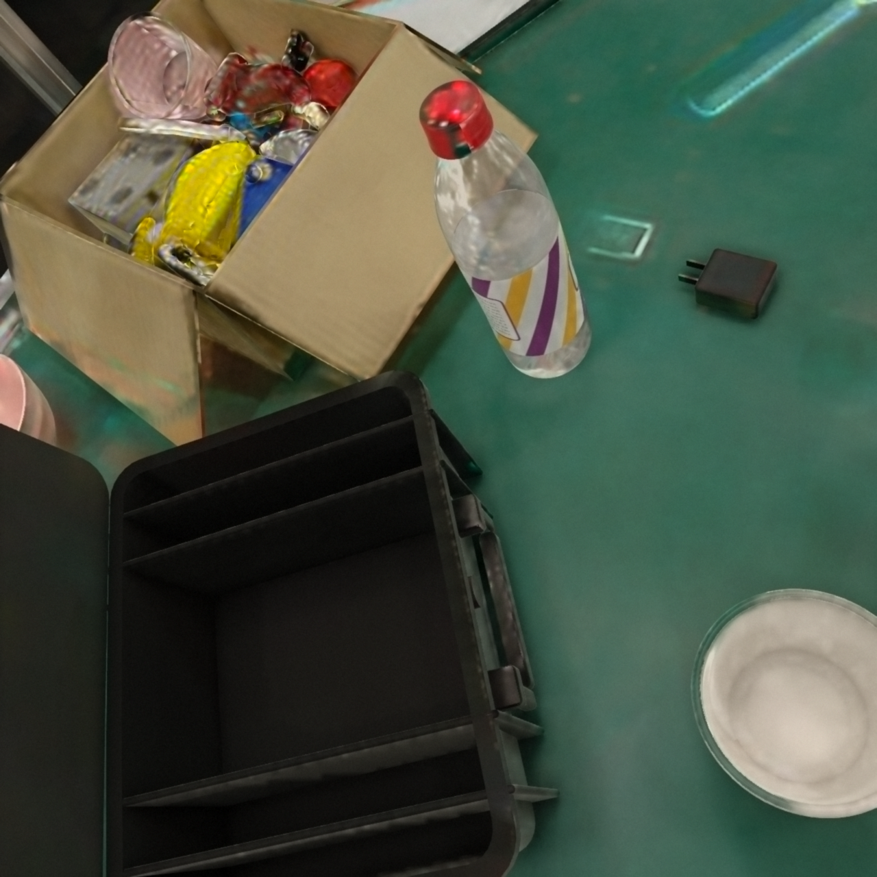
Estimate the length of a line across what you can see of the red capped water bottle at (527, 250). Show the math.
True size ~ 6.0 cm
Edges: (465, 278), (564, 235)
Size in the image = sqrt((564 - 465)**2 + (278 - 235)**2) = 108 px
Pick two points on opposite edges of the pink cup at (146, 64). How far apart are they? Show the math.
True size ~ 8.1 cm
Edges: (108, 54), (208, 80)
Size in the image = sqrt((208 - 108)**2 + (80 - 54)**2) = 103 px
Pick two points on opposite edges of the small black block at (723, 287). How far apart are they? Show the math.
True size ~ 3.8 cm
Edges: (718, 309), (734, 252)
Size in the image = sqrt((734 - 718)**2 + (309 - 252)**2) = 59 px
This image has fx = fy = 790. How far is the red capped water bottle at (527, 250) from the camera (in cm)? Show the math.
Depth = focal length * true size / size in the image = 790 * 6.0 / 108 = 43.9 cm
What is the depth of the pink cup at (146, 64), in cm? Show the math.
Depth = focal length * true size / size in the image = 790 * 8.1 / 103 = 62.1 cm
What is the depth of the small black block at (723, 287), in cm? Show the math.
Depth = focal length * true size / size in the image = 790 * 3.8 / 59 = 50.9 cm
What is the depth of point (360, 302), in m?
0.542
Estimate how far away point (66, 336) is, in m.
0.652
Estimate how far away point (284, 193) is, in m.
0.535
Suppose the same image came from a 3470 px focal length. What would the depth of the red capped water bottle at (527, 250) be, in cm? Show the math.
Depth = focal length * true size / size in the image = 3470 * 6.0 / 108 = 192.8 cm
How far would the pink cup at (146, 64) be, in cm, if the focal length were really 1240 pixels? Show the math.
Depth = focal length * true size / size in the image = 1240 * 8.1 / 103 = 97.5 cm
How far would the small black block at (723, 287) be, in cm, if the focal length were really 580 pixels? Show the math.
Depth = focal length * true size / size in the image = 580 * 3.8 / 59 = 37.4 cm
